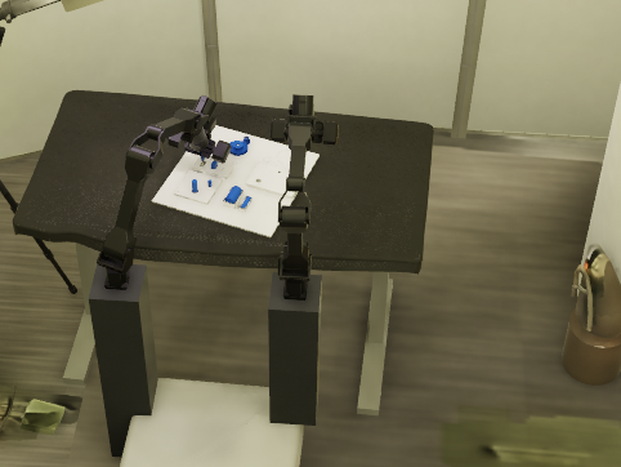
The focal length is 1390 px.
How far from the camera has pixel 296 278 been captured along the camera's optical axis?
12.554 ft

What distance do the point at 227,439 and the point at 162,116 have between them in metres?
1.04

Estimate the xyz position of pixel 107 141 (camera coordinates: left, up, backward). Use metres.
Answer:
(0.630, 0.286, -4.340)

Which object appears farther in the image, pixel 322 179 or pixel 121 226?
pixel 322 179

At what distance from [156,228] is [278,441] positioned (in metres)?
0.74

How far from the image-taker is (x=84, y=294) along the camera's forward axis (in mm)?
4716

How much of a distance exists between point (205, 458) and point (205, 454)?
0.046 ft

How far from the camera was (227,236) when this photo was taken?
4.06m

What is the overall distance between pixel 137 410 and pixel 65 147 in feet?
2.75

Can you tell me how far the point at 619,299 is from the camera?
174.44 inches

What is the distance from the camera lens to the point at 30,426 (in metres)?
4.46

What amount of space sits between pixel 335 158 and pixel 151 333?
2.549 feet

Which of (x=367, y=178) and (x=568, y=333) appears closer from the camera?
(x=367, y=178)

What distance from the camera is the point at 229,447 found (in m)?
4.17

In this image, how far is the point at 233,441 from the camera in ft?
13.72

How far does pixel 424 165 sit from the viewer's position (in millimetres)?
4277

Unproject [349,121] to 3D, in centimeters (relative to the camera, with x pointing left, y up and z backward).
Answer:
(-12.5, 35.4, -442.0)

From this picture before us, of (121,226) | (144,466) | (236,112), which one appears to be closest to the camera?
(121,226)

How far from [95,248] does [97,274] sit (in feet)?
0.47

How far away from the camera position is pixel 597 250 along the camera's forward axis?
448.4cm

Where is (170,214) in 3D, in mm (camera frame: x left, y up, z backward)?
(412, 55, -4116)

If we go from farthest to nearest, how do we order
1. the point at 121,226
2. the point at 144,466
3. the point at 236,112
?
the point at 236,112, the point at 144,466, the point at 121,226

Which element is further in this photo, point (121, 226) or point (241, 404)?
point (241, 404)
